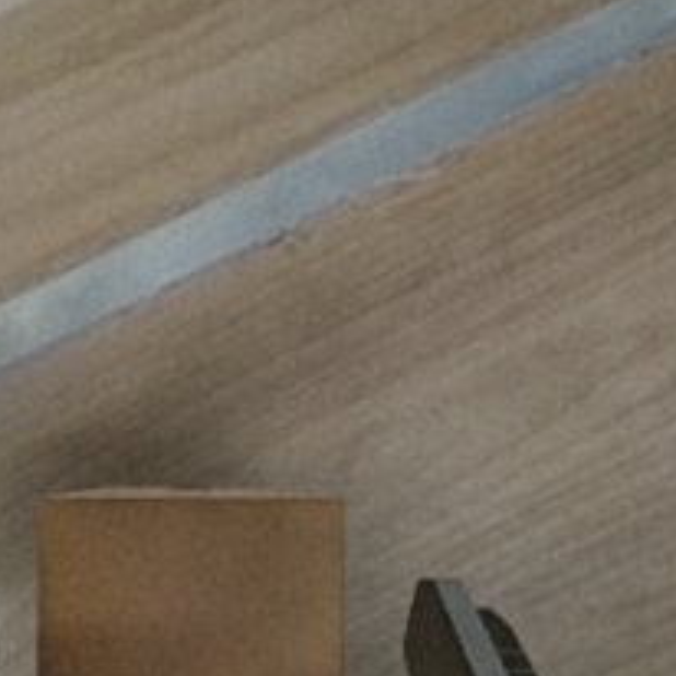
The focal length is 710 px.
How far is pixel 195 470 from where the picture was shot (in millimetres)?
217

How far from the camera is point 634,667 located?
23.5 centimetres

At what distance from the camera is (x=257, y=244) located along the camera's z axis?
235mm

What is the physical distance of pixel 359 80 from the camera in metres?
0.252

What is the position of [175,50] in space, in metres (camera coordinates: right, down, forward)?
(-0.054, -0.087, 0.241)

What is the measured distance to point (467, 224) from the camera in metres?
0.251

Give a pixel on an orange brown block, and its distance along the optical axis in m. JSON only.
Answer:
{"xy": [162, 612], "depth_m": 0.114}

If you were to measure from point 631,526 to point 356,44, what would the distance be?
17.6 cm

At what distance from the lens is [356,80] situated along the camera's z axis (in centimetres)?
25.2

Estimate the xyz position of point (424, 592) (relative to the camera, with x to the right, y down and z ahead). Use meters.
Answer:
(0.015, 0.046, 0.128)

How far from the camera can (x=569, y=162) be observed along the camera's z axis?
26.2 cm

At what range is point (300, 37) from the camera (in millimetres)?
251

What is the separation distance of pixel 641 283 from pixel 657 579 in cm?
9.4
